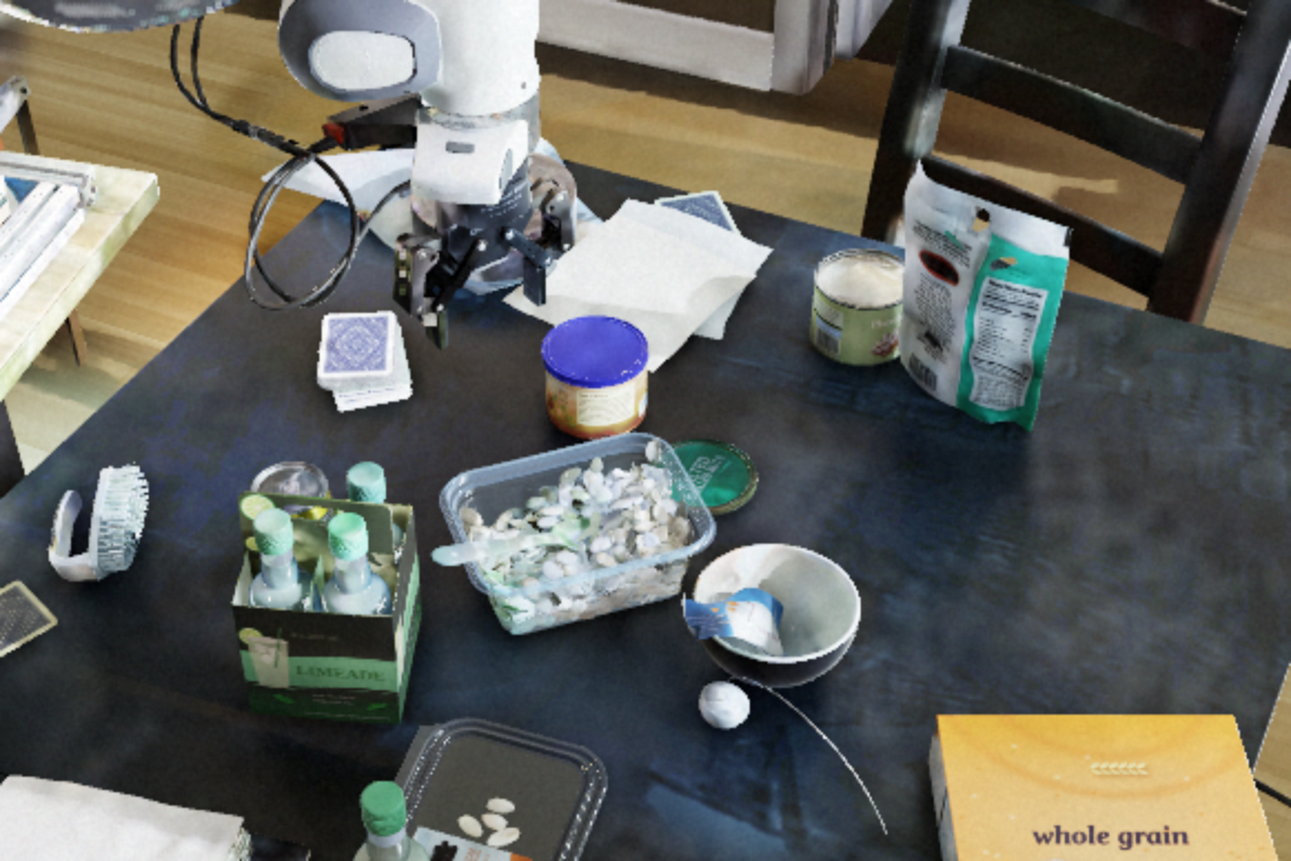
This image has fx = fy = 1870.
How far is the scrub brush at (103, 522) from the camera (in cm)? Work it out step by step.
Actual size ≈ 7.3 cm
Edge pixels: (55, 513), (141, 530)
Apparent size = √((141 - 55)² + (530 - 513)²) = 88 px
Distance = focal length · actual size / apparent size = 1870 · 7.3 / 88 = 155.1 cm
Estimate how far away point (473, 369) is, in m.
1.62
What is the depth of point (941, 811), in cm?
122.4
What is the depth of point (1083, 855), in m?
1.16
